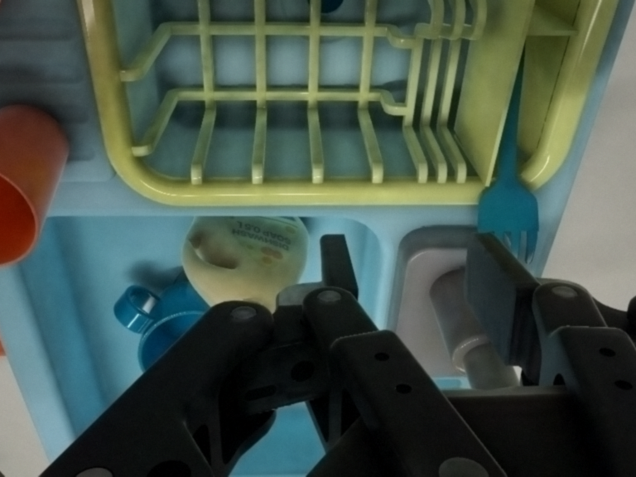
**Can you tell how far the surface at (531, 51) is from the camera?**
It's roughly 24.3 centimeters from the lens.

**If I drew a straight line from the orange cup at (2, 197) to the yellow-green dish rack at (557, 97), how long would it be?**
Straight line: 21.3 centimeters.

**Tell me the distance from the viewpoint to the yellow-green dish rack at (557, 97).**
About 22.4 centimeters.

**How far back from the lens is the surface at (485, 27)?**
Estimated at 23.7 centimeters.

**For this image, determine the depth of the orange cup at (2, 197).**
Roughly 21.6 centimeters from the viewpoint.

